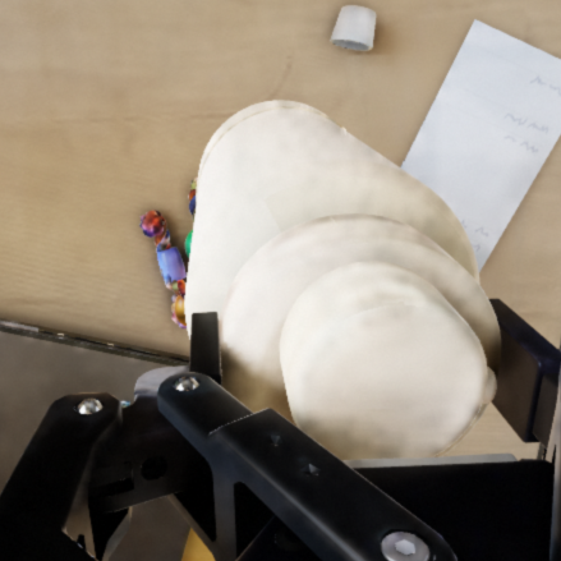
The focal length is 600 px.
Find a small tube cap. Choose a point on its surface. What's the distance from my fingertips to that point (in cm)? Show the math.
Where the fingertips would meet: at (338, 327), depth ≈ 17.4 cm
Small tube cap: at (353, 32), depth ≈ 36.4 cm
Forward = object depth - fingertip depth = 36.4 - 17.4 = 19.0 cm
Right of the fingertips ≈ 4.5 cm
Down from the fingertips ≈ -17.1 cm
Total distance = √(forward² + right² + down²) = √(19.0² + 4.5² + (-17.1)²) = 26.0 cm
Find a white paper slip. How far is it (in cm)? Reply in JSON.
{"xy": [486, 151], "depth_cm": 41.7}
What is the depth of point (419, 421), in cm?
12.4
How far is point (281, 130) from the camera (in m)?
0.234
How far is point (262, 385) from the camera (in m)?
0.145
